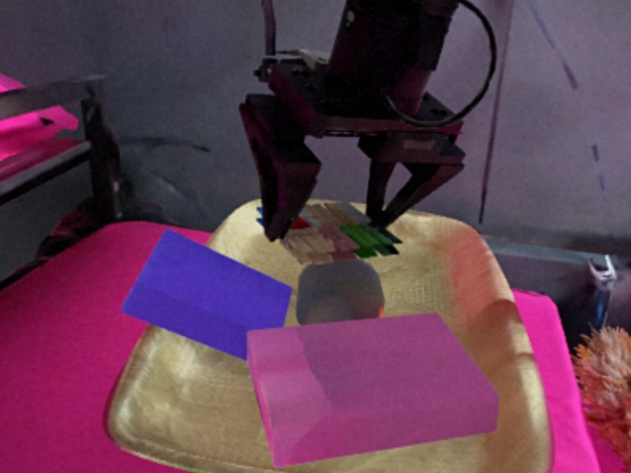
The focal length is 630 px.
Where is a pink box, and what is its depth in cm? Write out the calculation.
Pixel: (317, 386)
Edge pixels: (256, 400), (476, 363)
Span in the image = √((476 - 256)² + (400 - 363)²) = 223 px
True span ≈ 12.5 cm
Depth = focal length · true span / span in the image = 630 · 12.5 / 223 = 35.3 cm
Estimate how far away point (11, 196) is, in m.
0.476
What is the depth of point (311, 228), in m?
0.397
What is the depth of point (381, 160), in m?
0.351
